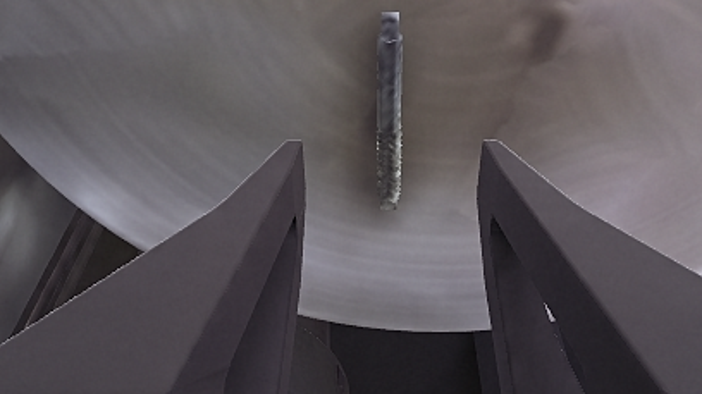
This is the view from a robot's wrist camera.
[INFO] jaw tips to the small tap near <386, 74> forward along the approach axis: 2.3 centimetres
[INFO] point <138, 229> distance from viewpoint: 17.8 centimetres
[INFO] left/right shift for point <138, 229>: Left: 6.4 centimetres
